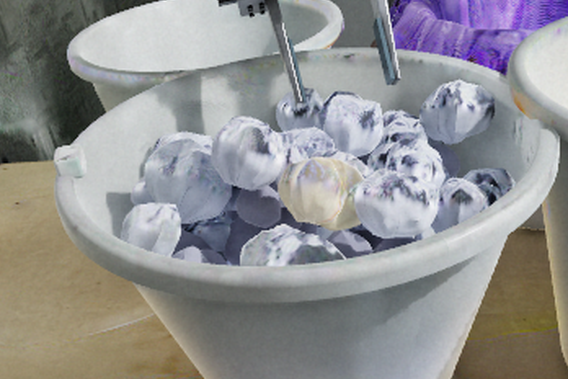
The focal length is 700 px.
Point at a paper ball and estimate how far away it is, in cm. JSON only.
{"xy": [350, 131], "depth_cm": 47.6}
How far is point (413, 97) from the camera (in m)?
0.552
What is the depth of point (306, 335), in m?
0.367
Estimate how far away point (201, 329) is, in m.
0.386
